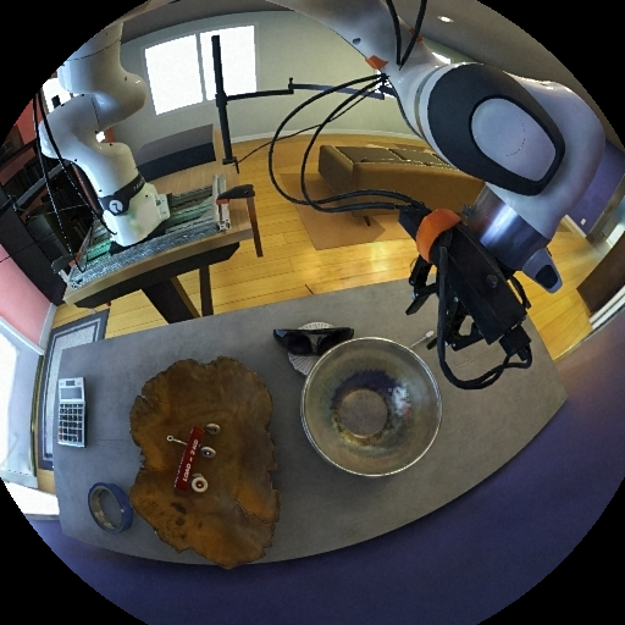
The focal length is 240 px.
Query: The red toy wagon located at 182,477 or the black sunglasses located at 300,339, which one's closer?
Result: the red toy wagon
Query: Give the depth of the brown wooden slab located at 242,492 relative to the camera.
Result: 254 mm
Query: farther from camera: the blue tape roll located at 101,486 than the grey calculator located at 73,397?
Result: no
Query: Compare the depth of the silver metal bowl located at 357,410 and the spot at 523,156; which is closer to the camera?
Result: the spot at 523,156
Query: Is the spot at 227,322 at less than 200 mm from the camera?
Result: no
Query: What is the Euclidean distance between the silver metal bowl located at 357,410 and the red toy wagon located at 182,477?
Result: 273 mm
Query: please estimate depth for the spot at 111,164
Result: 305 mm
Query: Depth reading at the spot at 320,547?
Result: 233 mm
